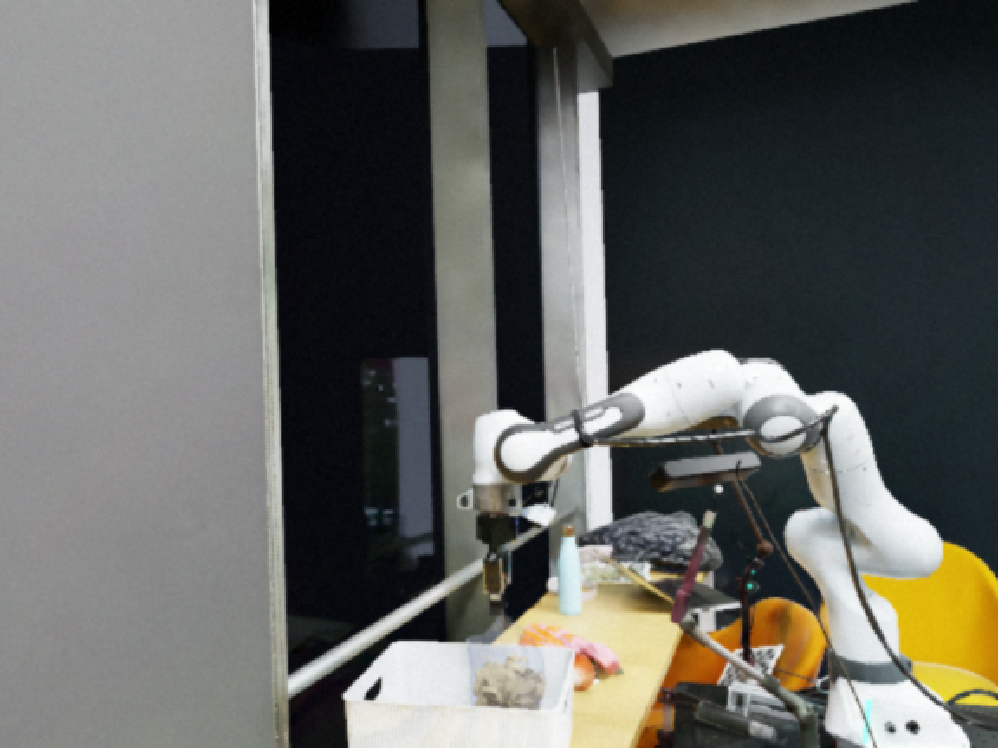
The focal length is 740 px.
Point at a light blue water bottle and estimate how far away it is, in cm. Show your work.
Position in the image: (572, 593)
Edge pixels: (570, 536), (570, 615)
Apparent span = 615 - 536 = 79 px
Real span ≈ 22.9 cm
Distance from the camera = focal length * real span / apparent span = 740 * 22.9 / 79 = 214.5 cm
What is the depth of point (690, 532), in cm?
276.0
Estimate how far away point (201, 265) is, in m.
1.097
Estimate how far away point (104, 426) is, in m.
0.934
